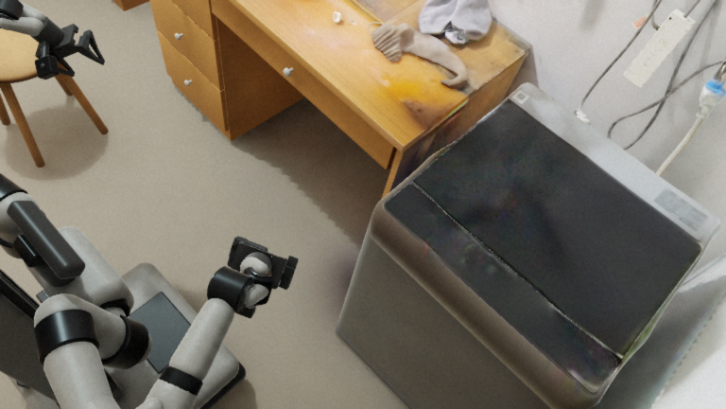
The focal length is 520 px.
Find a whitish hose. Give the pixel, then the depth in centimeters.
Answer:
[702,113], 111.7 centimeters

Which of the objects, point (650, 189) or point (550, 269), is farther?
point (650, 189)

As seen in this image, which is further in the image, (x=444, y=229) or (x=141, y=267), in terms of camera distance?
(x=141, y=267)

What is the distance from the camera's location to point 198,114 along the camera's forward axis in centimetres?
219.2

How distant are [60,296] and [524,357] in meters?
0.836

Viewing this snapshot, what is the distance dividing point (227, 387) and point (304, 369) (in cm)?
27.0

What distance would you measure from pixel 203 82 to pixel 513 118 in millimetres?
1231

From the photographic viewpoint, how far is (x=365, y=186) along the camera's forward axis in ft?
6.960

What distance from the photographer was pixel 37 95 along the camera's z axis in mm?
2122

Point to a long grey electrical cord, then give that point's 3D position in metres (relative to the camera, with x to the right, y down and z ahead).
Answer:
(683, 54), at (0.729, -0.340, 1.171)

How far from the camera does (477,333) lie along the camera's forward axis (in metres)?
1.047

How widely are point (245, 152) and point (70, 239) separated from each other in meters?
1.141

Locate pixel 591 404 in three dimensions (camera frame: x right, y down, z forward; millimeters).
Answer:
(414, 363, 935)

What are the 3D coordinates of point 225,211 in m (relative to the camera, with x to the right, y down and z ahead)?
(-0.525, 0.027, 1.969)

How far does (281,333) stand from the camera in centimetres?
175.8

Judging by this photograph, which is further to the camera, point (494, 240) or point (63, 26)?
point (63, 26)

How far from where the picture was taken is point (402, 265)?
3.654 ft

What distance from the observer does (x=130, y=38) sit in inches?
92.94

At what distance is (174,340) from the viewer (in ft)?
4.901

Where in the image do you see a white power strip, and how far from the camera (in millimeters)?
(646,59), 1169 millimeters
